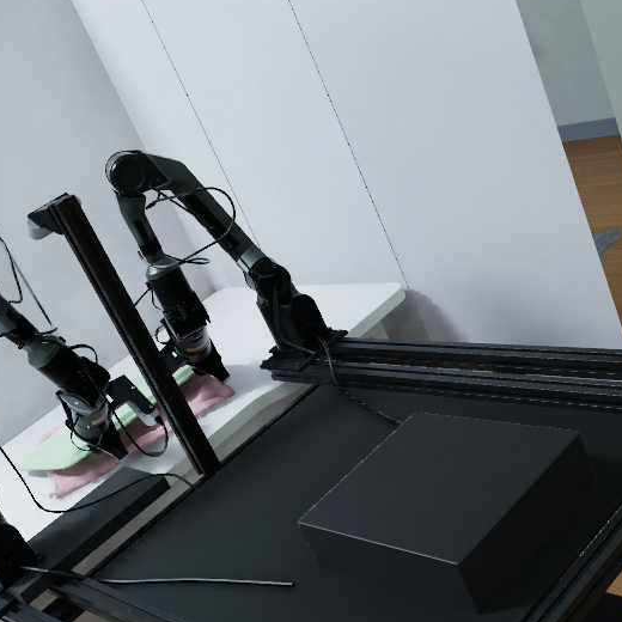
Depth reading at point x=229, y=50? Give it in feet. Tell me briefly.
Looks like 6.7 feet.
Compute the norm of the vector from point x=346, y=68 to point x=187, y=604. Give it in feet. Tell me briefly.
approx 3.3 feet
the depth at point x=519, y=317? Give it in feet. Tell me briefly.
6.4 feet, roughly.
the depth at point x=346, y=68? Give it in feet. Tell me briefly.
6.2 feet or so.
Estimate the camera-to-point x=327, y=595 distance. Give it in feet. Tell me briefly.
Depth: 3.9 feet.
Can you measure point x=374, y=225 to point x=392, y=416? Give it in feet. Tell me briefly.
Best guess: 2.0 feet.
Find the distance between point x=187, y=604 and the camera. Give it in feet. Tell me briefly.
4.2 feet, roughly.
